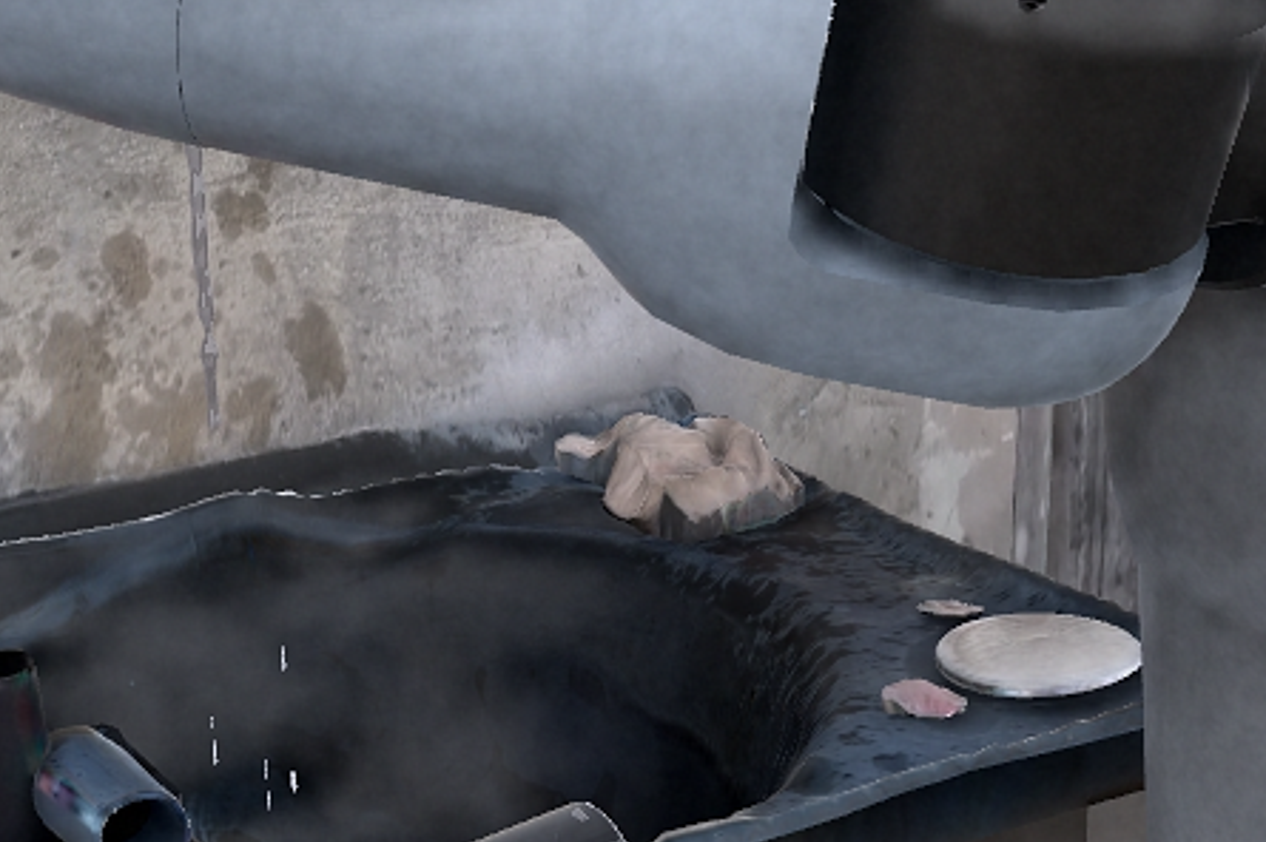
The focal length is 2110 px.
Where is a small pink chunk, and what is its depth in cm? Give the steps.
Position in the image: (926, 704)
Endpoints: (882, 699), (963, 699)
Apparent size = 963 - 882 = 81 px
Real size ≈ 3.7 cm
Distance = focal length · real size / apparent size = 2110 · 3.7 / 81 = 96.4 cm
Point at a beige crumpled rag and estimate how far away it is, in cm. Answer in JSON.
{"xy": [718, 473], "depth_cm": 117.6}
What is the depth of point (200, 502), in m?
1.211
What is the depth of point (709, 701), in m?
1.110
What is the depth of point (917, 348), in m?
0.479
